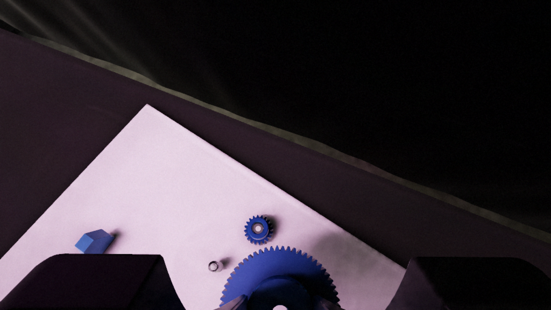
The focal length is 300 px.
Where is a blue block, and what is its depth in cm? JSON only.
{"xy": [96, 245], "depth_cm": 21.2}
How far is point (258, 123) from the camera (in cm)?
112.7
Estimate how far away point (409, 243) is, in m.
0.238
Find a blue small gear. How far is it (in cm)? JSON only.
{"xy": [268, 230], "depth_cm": 22.4}
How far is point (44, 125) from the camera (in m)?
0.275
